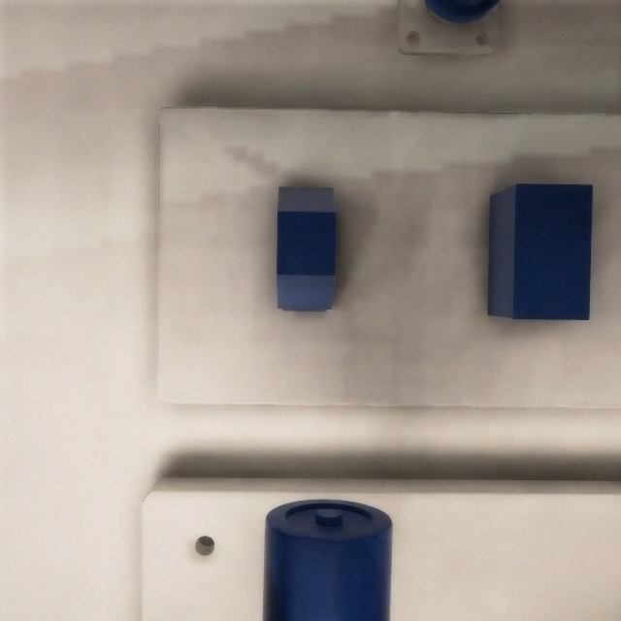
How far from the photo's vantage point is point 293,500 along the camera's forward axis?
12.2 centimetres

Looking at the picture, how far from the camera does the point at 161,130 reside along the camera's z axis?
11.9 cm

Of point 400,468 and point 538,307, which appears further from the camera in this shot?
point 400,468

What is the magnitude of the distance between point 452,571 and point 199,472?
0.158 feet

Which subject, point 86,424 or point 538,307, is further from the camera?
point 86,424

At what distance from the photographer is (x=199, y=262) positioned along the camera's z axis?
120 mm

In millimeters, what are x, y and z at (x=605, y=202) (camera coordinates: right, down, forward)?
(50, -18, 121)

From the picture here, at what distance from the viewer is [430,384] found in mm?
121

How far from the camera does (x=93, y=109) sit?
0.127 m

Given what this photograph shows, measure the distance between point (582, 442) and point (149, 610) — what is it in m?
0.083

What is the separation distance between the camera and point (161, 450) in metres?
0.129

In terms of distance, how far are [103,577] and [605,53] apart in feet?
0.434

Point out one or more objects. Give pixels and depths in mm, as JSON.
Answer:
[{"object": "small blue block", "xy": [312, 259], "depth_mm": 105}]

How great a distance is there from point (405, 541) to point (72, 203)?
0.084 meters

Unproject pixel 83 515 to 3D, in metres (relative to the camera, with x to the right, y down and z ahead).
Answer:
(-0.041, 0.038, 0.130)

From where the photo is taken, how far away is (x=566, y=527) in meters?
0.123

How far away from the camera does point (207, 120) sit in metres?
0.119
